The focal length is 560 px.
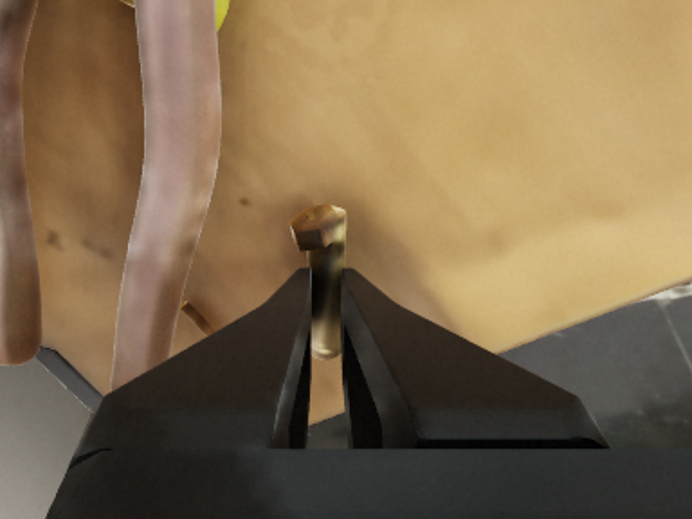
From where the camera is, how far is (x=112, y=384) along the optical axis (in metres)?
0.140

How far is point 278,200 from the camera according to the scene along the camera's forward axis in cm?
14.0

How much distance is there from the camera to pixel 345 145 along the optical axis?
0.424ft

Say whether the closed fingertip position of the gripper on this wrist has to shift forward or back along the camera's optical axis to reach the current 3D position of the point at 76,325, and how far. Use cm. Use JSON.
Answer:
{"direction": "forward", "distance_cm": 4.6}

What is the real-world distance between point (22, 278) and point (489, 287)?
0.373ft

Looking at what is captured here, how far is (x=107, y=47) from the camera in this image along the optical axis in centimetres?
12.8

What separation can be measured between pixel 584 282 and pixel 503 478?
9.7cm

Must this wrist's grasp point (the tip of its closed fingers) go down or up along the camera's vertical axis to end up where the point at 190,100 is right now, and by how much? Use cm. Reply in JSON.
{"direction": "up", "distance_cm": 3.7}

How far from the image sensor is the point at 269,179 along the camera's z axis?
0.451ft

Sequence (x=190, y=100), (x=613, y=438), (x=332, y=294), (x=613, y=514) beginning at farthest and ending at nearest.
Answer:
(x=613, y=438) > (x=332, y=294) > (x=190, y=100) > (x=613, y=514)

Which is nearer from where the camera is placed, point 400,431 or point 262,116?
point 400,431

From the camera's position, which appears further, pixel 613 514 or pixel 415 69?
pixel 415 69

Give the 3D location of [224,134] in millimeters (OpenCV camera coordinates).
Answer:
(-30, -30, 133)

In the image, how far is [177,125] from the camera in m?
0.104

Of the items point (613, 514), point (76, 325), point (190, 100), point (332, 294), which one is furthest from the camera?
point (76, 325)

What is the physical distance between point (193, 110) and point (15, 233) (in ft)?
0.180

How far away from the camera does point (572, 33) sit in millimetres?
109

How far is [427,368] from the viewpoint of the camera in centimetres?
6.7

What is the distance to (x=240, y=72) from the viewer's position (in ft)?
0.410

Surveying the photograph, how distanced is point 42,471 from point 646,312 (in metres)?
1.219

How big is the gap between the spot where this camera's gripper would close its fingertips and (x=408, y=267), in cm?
2.4

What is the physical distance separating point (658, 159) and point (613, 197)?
1.1cm

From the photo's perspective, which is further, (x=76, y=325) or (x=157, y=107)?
(x=76, y=325)

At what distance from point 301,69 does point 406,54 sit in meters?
0.023

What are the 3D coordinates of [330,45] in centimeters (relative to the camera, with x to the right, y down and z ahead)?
(-0.3, -4.6, 11.8)

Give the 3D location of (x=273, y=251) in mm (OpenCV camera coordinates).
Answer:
(-20, -2, 149)

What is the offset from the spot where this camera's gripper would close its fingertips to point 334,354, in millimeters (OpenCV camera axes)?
(2, 16, 7)
